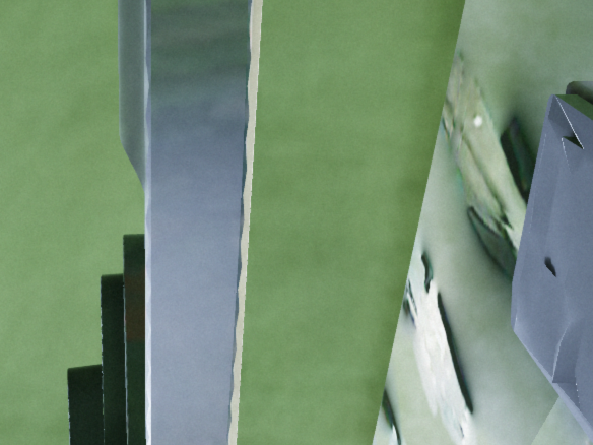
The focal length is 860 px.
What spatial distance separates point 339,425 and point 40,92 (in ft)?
1.993

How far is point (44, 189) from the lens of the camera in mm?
929

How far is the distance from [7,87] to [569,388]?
0.856 m

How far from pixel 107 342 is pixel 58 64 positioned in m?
0.636

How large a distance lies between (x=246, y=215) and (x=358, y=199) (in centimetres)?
88.2

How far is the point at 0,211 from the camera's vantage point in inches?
36.86

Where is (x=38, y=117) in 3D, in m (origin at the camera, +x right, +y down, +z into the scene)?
(-0.272, -0.110, 0.880)

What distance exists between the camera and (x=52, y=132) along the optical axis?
0.892 metres

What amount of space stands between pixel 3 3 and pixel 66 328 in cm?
41.8

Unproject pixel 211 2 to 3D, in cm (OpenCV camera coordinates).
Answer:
(-0.7, -1.8, 6.8)

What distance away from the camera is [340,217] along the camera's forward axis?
100.7 cm

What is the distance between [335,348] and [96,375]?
76.7 cm

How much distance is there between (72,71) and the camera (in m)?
0.858

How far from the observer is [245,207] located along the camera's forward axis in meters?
0.117

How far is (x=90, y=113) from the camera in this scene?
88.7cm

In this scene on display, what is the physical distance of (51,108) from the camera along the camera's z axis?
87.7 centimetres

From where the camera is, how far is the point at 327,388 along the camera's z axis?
1.151 m

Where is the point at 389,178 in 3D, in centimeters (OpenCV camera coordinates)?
(10.1, -5.0, 98.6)
